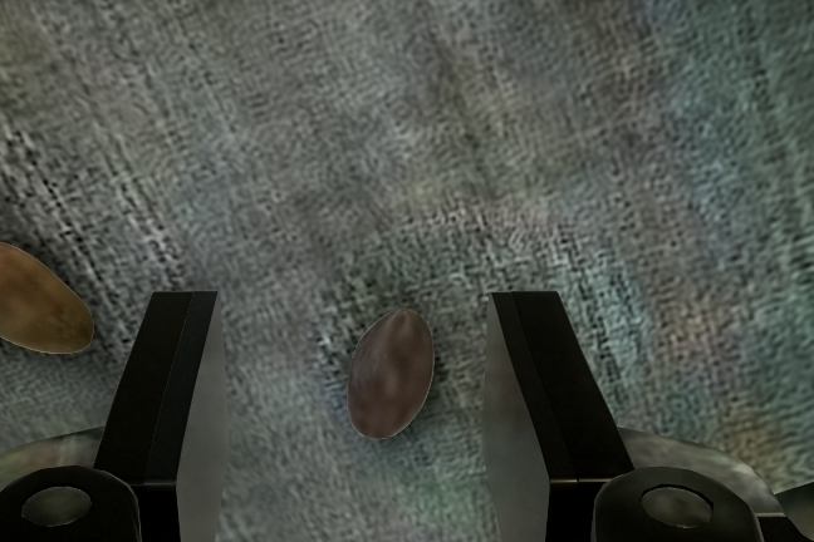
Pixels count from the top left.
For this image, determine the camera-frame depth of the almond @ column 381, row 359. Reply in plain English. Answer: The camera's distance to the almond @ column 381, row 359 comes out to 13.7 cm.
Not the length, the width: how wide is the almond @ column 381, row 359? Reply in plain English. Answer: In reality, the almond @ column 381, row 359 is 1.0 cm wide.
